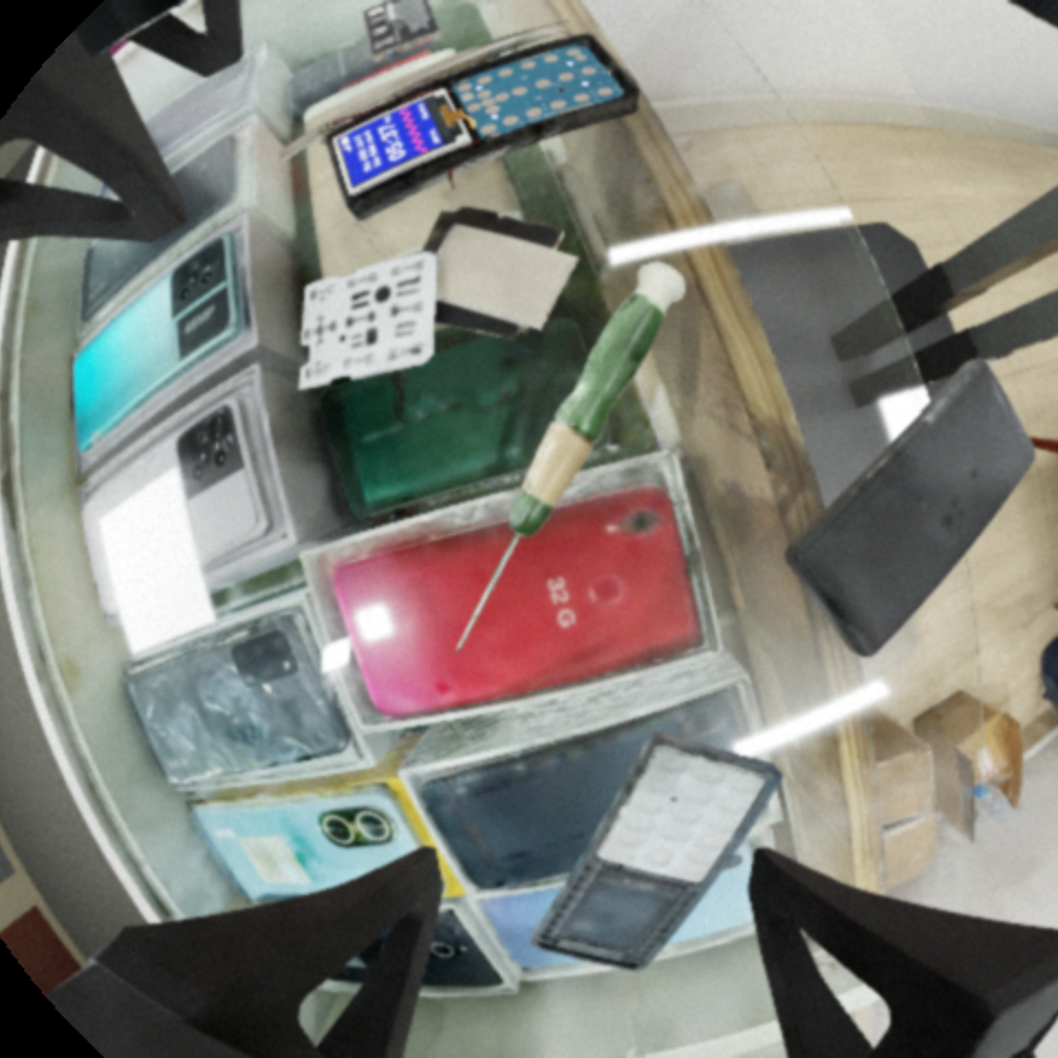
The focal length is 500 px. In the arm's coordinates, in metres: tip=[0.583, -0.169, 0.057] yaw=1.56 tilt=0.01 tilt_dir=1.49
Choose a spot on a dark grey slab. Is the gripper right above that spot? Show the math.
Dark grey slab: at (944, 481)
Spot straight below the gripper: (593, 763)
Error right in the image ≈ 0.117 m
Error up in the image ≈ 0.093 m
Image right, in the arm's axes = (cos(yaw), sin(yaw)) = (cos(1.56), sin(1.56)) = (0.011, 1.000)
Image up, in the arm's axes = (-sin(yaw), cos(yaw)) = (-1.000, 0.011)
Move = error right × image right + error up × image up = 0.117 × (0.011, 1.000) + 0.093 × (-1.000, 0.011) = (-0.092, 0.118) m
New position = tip + move = (0.583, -0.169) + (-0.092, 0.118) = (0.491, -0.051) m
Length of the move = √((-0.092)² + 0.118²) = 0.150 m
Lined up (within 0.02 m)? 0.150 ≥ 0.02, so no
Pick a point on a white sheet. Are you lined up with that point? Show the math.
White sheet: at (362, 325)
Spot straight below the gripper: (593, 763)
Error right in the image ≈ -0.076 m
Error up in the image ≈ 0.142 m
Image right, in the arm's axes = (cos(yaw), sin(yaw)) = (cos(1.56), sin(1.56)) = (0.011, 1.000)
Image up, in the arm's axes = (-sin(yaw), cos(yaw)) = (-1.000, 0.011)
Move = error right × image right + error up × image up = -0.076 × (0.011, 1.000) + 0.142 × (-1.000, 0.011) = (-0.143, -0.074) m
New position = tip + move = (0.583, -0.169) + (-0.143, -0.074) = (0.440, -0.243) m
Length of the move = √((-0.143)² + (-0.074)²) = 0.161 m
Lined up (within 0.02 m)? 0.161 ≥ 0.02, so no
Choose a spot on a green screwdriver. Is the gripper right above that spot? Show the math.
Green screwdriver: at (613, 351)
Spot straight below the gripper: (593, 763)
Error right in the image ≈ 0.006 m
Error up in the image ≈ 0.126 m
Image right, in the arm's axes = (cos(yaw), sin(yaw)) = (cos(1.56), sin(1.56)) = (0.011, 1.000)
Image up, in the arm's axes = (-sin(yaw), cos(yaw)) = (-1.000, 0.011)
Move = error right × image right + error up × image up = 0.006 × (0.011, 1.000) + 0.126 × (-1.000, 0.011) = (-0.126, 0.007) m
New position = tip + move = (0.583, -0.169) + (-0.126, 0.007) = (0.457, -0.162) m
Length of the move = √((-0.126)² + 0.007²) = 0.126 m
Lined up (within 0.02 m)? 0.126 ≥ 0.02, so no
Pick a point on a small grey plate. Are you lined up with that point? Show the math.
Small grey plate: at (510, 270)
Spot straight below the gripper: (593, 763)
Error right in the image ≈ -0.027 m
Error up in the image ≈ 0.158 m
Image right, in the arm's axes = (cos(yaw), sin(yaw)) = (cos(1.56), sin(1.56)) = (0.011, 1.000)
Image up, in the arm's axes = (-sin(yaw), cos(yaw)) = (-1.000, 0.011)
Move = error right × image right + error up × image up = -0.027 × (0.011, 1.000) + 0.158 × (-1.000, 0.011) = (-0.158, -0.025) m
New position = tip + move = (0.583, -0.169) + (-0.158, -0.025) = (0.425, -0.194) m
Length of the move = √((-0.158)² + (-0.025)²) = 0.160 m
Lined up (within 0.02 m)? 0.160 ≥ 0.02, so no
